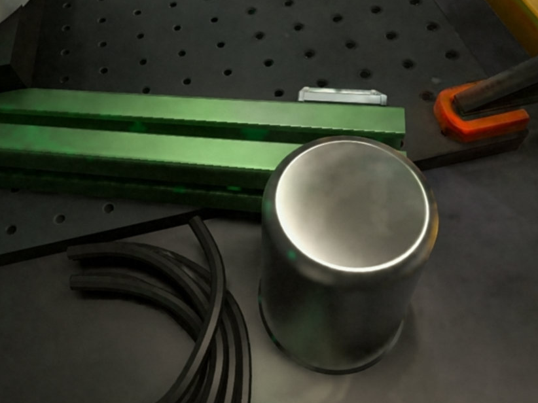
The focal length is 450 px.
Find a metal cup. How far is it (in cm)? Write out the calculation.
Location: (329, 252)
Edge pixels: (261, 224), (417, 283)
Span in the image = sqrt((417 - 261)^2 + (283 - 224)^2) = 167 px
Real span ≈ 4.7 cm
Depth = focal length * real span / span in the image = 450 * 4.7 / 167 = 12.7 cm
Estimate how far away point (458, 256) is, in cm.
21.0
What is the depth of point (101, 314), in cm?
21.4
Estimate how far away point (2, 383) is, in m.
0.202
